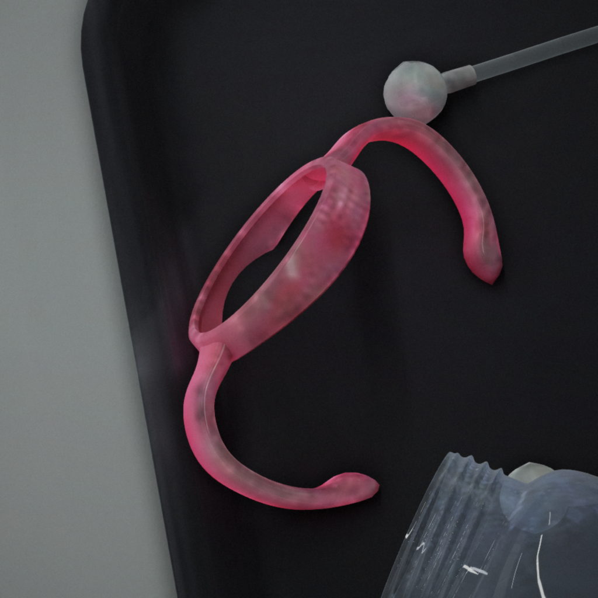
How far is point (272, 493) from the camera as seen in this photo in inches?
23.65

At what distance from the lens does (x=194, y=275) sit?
0.645 meters

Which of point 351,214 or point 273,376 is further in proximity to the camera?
point 273,376

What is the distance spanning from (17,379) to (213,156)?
0.278 ft

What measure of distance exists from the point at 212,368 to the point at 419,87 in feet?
0.355

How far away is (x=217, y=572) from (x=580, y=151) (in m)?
0.164

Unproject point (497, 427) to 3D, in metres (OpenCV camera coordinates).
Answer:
(0.053, 0.034, 0.631)

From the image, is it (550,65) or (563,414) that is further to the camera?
(550,65)

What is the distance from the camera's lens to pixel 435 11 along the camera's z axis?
0.683m

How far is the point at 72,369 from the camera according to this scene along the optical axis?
0.637 metres

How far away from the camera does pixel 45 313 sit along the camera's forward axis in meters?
0.643

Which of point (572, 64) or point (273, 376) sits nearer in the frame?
point (273, 376)

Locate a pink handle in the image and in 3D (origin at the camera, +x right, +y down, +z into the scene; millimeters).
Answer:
(291, 287), at (-2, -3, 588)

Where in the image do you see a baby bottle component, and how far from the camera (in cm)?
(422, 96), 65.2 cm

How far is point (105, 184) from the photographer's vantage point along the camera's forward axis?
2.096ft

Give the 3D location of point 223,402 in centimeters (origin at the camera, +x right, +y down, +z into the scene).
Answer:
(-2.0, 2.8, 63.1)

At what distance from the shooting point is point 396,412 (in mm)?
632

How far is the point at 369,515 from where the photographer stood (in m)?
0.620

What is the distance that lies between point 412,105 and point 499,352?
0.240ft
